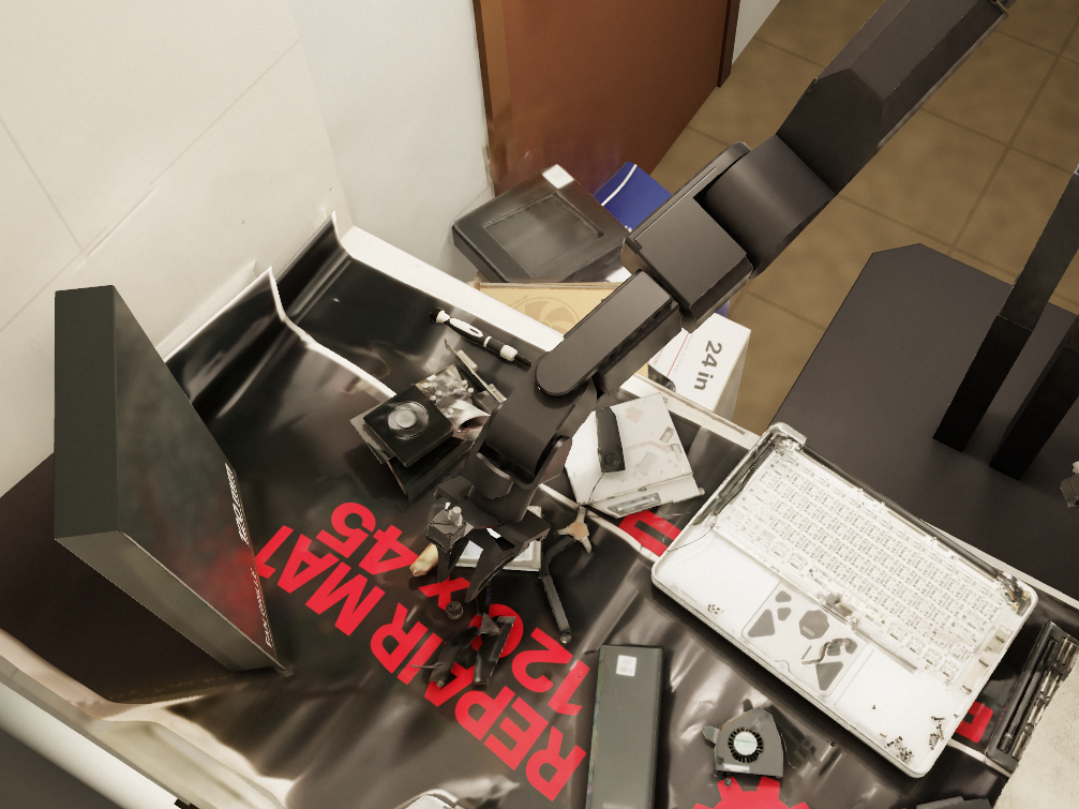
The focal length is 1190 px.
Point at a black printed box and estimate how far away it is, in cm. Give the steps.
Position in the image: (171, 550)
Edge pixels: (85, 287), (179, 632)
Size in the image = √((179 - 85)² + (632 - 287)²) = 358 px
True size ≈ 30.1 cm
Distance = focal length · true size / size in the image = 1190 · 30.1 / 358 = 100.1 cm
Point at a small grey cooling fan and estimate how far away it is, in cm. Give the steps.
Position in the image: (743, 749)
Edge pixels: (715, 761), (779, 738)
Size in the image = √((779 - 715)² + (761 - 738)²) = 68 px
True size ≈ 6.5 cm
Distance = focal length · true size / size in the image = 1190 · 6.5 / 68 = 113.8 cm
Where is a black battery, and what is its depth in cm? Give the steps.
Position in the image: (620, 698)
Edge pixels: (593, 724), (658, 729)
Size in the image = √((658 - 593)² + (729 - 724)²) = 65 px
True size ≈ 6.2 cm
Distance = focal length · true size / size in the image = 1190 · 6.2 / 65 = 113.5 cm
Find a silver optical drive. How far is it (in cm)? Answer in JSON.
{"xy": [673, 473], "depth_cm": 127.2}
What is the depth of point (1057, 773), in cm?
111.4
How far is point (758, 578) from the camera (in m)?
1.212
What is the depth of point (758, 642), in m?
1.177
